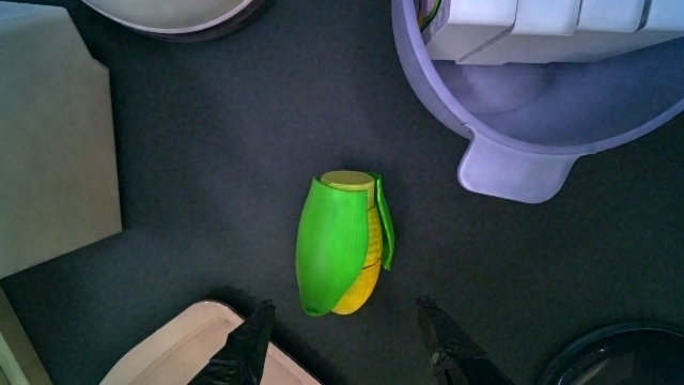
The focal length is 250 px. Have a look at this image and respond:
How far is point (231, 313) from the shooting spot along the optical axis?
0.149m

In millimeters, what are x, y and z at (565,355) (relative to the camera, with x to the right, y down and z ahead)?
(143, 104, 163)

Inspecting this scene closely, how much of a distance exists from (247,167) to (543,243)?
18.2 centimetres

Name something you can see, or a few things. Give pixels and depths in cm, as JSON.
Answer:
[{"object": "white block", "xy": [559, 25], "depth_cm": 8.3}]

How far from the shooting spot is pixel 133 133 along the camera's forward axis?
141 millimetres

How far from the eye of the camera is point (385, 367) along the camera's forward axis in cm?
17.2

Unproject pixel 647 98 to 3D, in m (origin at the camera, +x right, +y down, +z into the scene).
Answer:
(0.118, -0.036, 0.099)

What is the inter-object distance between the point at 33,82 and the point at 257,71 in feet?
0.281

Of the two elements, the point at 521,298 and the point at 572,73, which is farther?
the point at 521,298

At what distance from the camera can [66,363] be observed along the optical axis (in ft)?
0.561

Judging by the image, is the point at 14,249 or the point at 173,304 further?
the point at 173,304

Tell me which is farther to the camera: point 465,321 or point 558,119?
point 465,321

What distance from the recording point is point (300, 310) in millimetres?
163

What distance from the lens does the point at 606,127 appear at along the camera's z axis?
0.330 ft

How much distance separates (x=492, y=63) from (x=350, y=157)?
81 mm

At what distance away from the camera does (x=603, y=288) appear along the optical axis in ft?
0.526

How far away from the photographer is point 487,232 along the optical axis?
0.502ft

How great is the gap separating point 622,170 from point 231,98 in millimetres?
224
